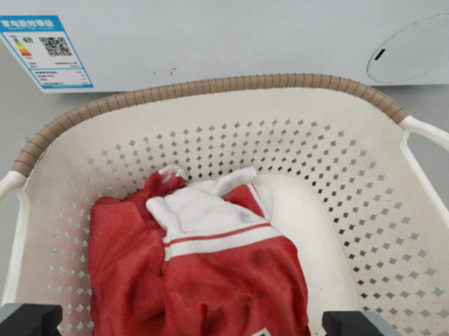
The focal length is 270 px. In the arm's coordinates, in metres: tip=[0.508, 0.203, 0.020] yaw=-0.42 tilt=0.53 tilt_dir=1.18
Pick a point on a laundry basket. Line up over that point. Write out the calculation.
Laundry basket: at (247, 101)
Going straight down, the gripper lands at: (195, 318)
Error right in the image ≈ 0.038 m
Error up in the image ≈ 0.159 m
Image right, in the arm's axes = (cos(yaw), sin(yaw)) = (cos(-0.42), sin(-0.42)) = (0.913, -0.408)
Image up, in the arm's axes = (-sin(yaw), cos(yaw)) = (0.408, 0.913)
Move = error right · image right + error up · image up = 0.038 · (0.913, -0.408) + 0.159 · (0.408, 0.913) = (0.100, 0.130) m
Goal = tip + move = (0.508, 0.203) + (0.100, 0.130) = (0.608, 0.333) m
Distance to move = √(0.100² + 0.130²) = 0.164 m
Lined up already (within 0.02 m)? 0.164 ≥ 0.02, so no
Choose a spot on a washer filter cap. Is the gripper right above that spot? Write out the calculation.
Washer filter cap: at (415, 56)
Going straight down, the gripper lands at: (195, 318)
Error right in the image ≈ 0.264 m
Error up in the image ≈ 0.286 m
Image right, in the arm's axes = (cos(yaw), sin(yaw)) = (cos(-0.42), sin(-0.42)) = (0.913, -0.408)
Image up, in the arm's axes = (-sin(yaw), cos(yaw)) = (0.408, 0.913)
Move = error right · image right + error up · image up = 0.264 · (0.913, -0.408) + 0.286 · (0.408, 0.913) = (0.358, 0.153) m
Goal = tip + move = (0.508, 0.203) + (0.358, 0.153) = (0.866, 0.356) m
Distance to move = √(0.358² + 0.153²) = 0.389 m
Lined up (within 0.02 m)? 0.389 ≥ 0.02, so no
